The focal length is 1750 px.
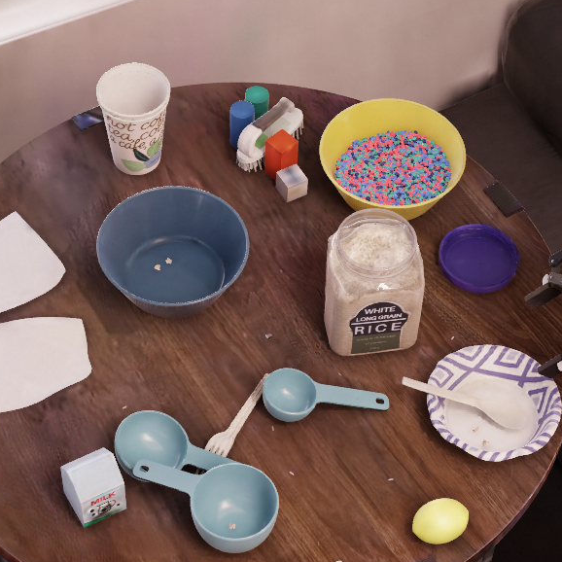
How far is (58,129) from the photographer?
2.193 metres

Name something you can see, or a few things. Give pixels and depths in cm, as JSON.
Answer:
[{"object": "patterned paper cup", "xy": [128, 87], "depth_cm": 212.2}, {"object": "dark blue large bowl", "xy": [184, 288], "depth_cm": 204.4}, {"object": "wooden spoon", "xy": [505, 412], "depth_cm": 194.9}, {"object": "white scrub brush", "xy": [256, 151], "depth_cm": 214.2}, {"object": "paper napkin", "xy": [12, 359], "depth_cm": 197.8}, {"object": "colorful small pellets", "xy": [371, 145], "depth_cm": 215.9}]

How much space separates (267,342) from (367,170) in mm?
271

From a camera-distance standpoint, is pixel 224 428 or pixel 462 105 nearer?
pixel 224 428

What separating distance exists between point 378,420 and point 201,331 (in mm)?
231

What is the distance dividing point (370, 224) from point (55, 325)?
0.379 metres

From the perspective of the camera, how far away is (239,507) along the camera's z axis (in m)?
1.868

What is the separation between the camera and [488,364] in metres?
1.970

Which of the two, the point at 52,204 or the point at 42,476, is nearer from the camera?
the point at 42,476

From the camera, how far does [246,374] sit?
1.976 meters

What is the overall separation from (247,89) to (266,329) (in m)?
0.328

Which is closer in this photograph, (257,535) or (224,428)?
(257,535)

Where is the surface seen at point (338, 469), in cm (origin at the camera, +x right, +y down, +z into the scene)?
(6.3, 20.4, 190.5)

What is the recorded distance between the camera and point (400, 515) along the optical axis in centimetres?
187.3

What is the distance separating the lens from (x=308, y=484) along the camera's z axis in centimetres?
189.2

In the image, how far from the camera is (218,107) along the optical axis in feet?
7.294

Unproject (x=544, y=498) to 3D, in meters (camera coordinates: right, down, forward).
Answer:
(0.464, 0.383, 3.115)

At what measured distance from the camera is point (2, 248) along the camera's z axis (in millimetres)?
2071
